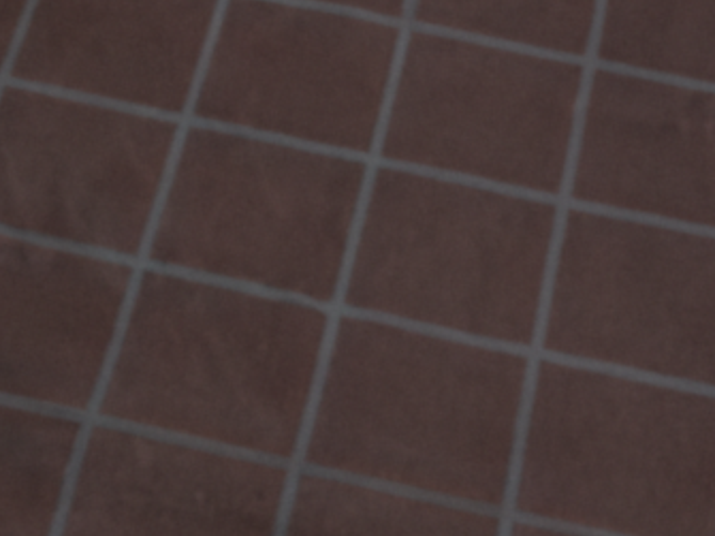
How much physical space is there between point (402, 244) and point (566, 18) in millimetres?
76

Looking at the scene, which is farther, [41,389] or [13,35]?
[13,35]

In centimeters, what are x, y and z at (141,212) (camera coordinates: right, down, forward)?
(-5.2, -1.3, 34.0)

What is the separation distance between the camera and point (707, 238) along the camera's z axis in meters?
0.340

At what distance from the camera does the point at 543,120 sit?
351 millimetres

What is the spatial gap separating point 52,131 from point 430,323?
104mm

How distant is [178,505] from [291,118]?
9.9 centimetres

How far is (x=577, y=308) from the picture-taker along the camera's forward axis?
33.4 centimetres

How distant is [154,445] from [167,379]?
0.016 metres

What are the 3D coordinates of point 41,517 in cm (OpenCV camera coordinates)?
(-6.9, 5.4, 31.3)

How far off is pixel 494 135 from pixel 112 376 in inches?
4.31

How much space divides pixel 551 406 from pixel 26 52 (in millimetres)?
157

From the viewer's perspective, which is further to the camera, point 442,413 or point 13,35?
point 13,35

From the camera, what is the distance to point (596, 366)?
329mm

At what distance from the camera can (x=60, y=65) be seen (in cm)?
35.4

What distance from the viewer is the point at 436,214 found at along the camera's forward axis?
13.44 inches

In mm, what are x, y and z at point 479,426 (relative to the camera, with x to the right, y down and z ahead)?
(28, 36, 323)

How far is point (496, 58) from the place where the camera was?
1.170 ft

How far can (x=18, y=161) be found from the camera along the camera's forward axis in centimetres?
34.3

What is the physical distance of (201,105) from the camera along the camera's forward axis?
0.351m
